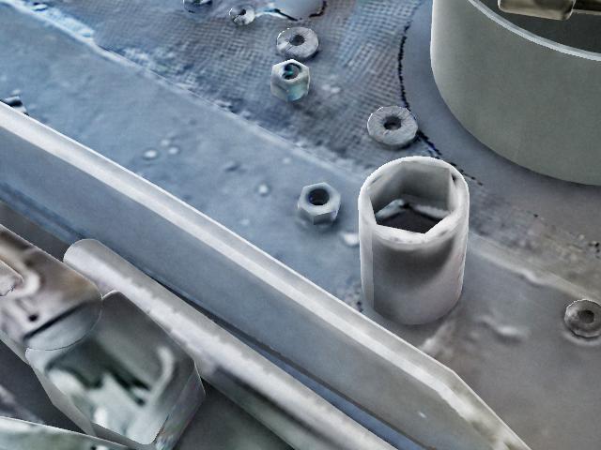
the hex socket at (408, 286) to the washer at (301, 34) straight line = 16.1 centimetres
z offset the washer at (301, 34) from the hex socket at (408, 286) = 11.5 centimetres
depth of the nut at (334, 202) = 38.5 centimetres
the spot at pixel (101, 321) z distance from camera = 34.0 centimetres
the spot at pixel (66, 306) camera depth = 33.8 centimetres
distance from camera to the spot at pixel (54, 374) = 33.0 centimetres
